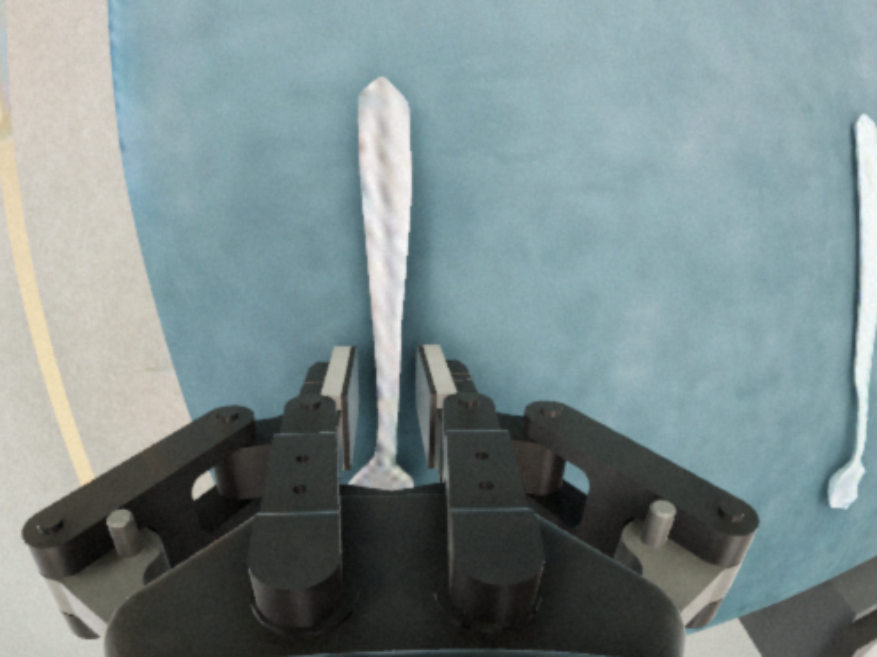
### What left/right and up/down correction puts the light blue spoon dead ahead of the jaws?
242 mm to the right and 65 mm down, roughly.

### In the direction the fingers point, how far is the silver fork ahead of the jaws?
Approximately 9 mm.

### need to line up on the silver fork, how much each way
The offset is 2 mm to the left and 81 mm up.

